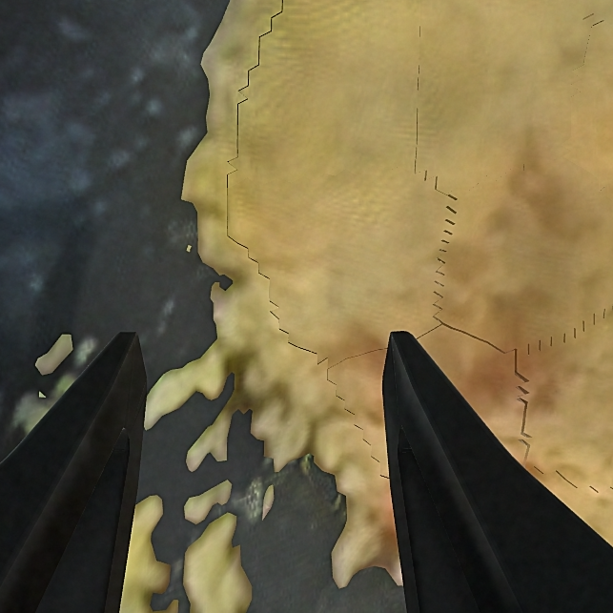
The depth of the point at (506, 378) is 240 mm.
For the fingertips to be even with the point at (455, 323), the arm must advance 90 mm.
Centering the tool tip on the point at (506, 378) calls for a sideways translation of 88 mm to the right.
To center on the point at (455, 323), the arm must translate right.
